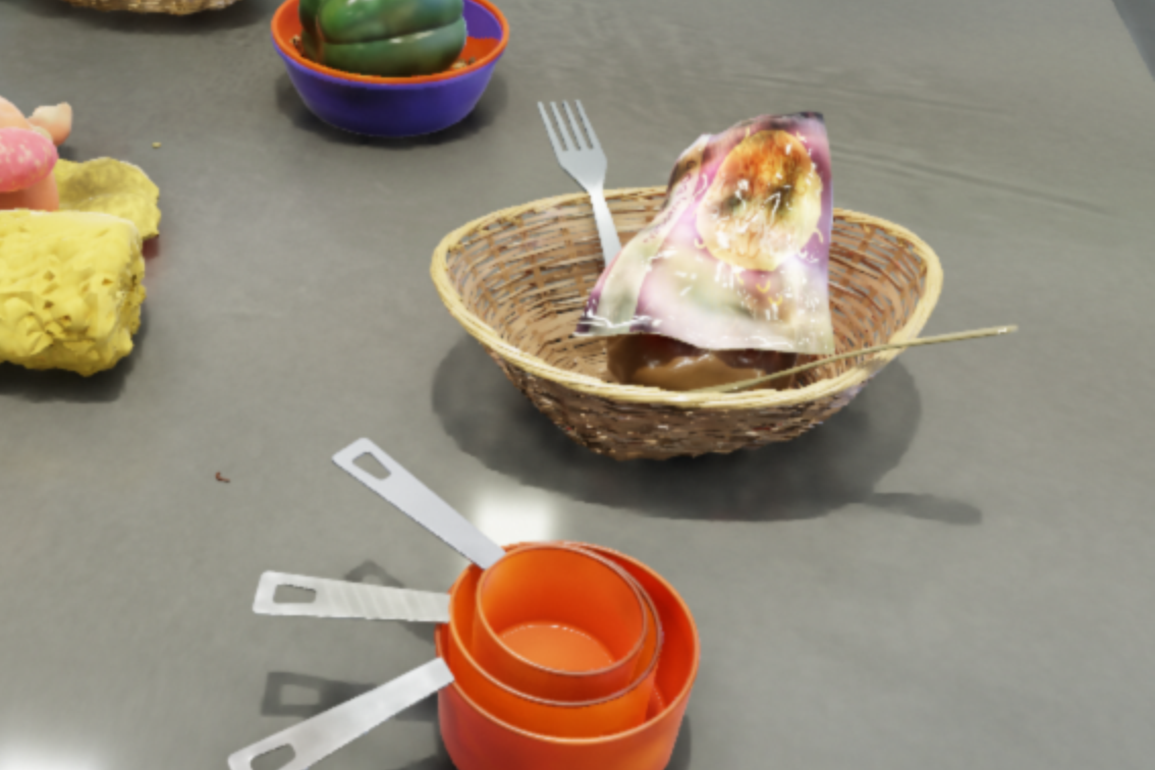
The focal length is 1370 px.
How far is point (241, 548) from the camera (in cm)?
54.9
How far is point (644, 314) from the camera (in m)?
0.578
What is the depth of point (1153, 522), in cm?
58.8
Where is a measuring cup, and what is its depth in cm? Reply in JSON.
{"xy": [542, 638], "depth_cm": 50.0}
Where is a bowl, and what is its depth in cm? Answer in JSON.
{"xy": [365, 104], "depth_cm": 77.1}
